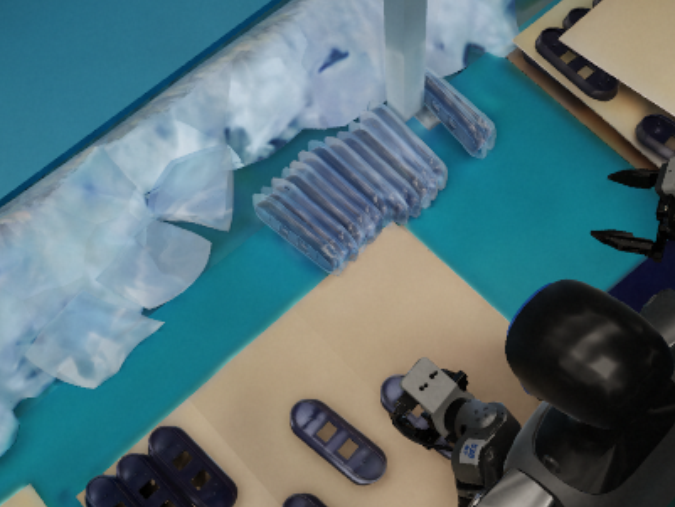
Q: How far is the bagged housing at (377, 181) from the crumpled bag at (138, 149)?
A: 0.37 m.
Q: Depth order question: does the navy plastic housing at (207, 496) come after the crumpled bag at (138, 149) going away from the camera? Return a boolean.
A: False
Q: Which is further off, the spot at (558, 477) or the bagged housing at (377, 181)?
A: The bagged housing at (377, 181).
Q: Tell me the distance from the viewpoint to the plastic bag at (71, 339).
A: 1.47 m.
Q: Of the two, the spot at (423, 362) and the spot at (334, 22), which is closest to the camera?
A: The spot at (423, 362).
